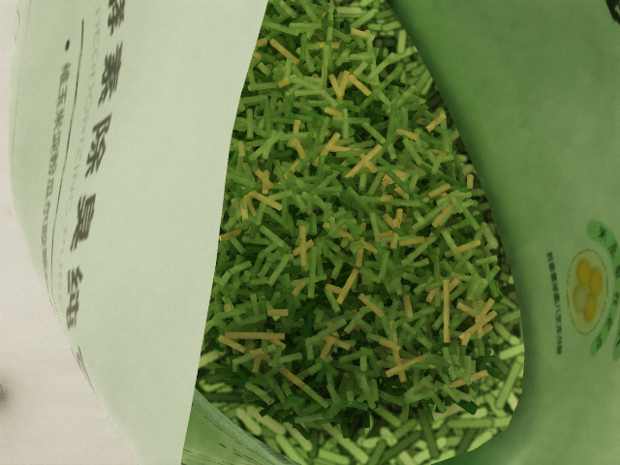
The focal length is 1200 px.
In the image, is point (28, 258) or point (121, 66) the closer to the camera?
point (121, 66)

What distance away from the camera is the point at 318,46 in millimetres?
326

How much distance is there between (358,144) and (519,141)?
4.2 cm

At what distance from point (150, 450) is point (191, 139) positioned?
40 millimetres

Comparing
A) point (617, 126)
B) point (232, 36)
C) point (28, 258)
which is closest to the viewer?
point (232, 36)

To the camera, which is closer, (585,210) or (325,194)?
(585,210)

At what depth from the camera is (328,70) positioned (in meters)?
0.330

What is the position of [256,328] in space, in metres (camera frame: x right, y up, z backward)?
(-0.014, -0.025, -0.308)

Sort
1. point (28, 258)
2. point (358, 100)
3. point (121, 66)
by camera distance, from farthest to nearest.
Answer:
point (28, 258) > point (358, 100) > point (121, 66)

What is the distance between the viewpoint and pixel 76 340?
7.66 inches

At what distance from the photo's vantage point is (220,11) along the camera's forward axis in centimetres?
14.9

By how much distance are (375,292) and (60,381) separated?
0.415 feet

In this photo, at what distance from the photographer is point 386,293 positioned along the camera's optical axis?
12.24 inches

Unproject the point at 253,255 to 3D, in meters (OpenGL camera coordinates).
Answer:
(-0.015, -0.006, -0.321)

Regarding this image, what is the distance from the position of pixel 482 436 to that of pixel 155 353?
0.559ft

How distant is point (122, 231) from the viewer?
176mm

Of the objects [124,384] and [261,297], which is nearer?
[124,384]

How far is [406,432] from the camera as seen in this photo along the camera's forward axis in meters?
0.308

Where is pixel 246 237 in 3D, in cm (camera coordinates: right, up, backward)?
(-1.7, -0.1, -31.4)

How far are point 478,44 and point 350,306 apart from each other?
7.7cm

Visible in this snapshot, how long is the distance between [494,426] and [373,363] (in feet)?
0.118

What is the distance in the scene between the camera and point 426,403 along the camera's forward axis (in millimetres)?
305

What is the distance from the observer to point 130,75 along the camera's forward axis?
0.194m
